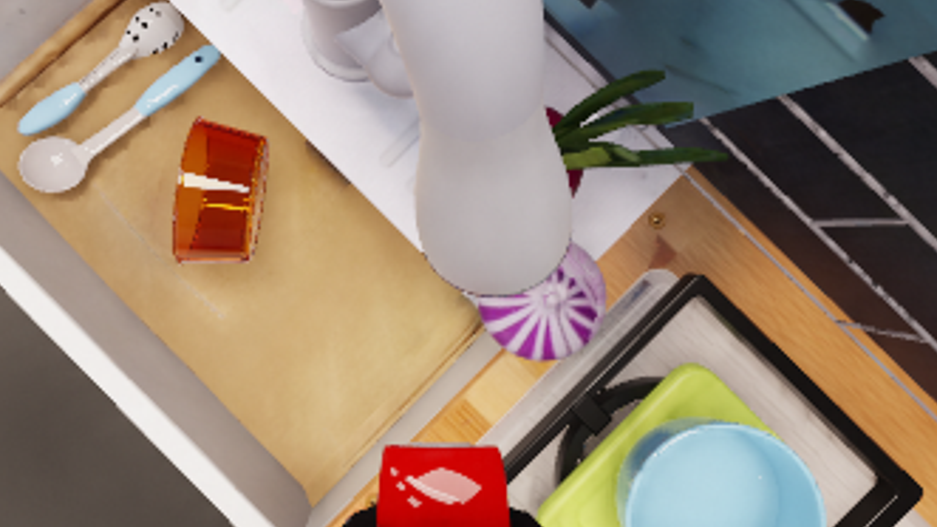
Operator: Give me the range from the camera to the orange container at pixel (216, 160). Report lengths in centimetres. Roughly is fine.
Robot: 30 centimetres
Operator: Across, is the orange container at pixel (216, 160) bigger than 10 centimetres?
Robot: no
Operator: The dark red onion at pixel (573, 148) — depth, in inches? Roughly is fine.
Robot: 8 inches
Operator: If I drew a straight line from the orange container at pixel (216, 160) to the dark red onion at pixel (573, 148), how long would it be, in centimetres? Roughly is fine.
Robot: 18 centimetres
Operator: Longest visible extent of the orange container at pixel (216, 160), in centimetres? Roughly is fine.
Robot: 8 centimetres
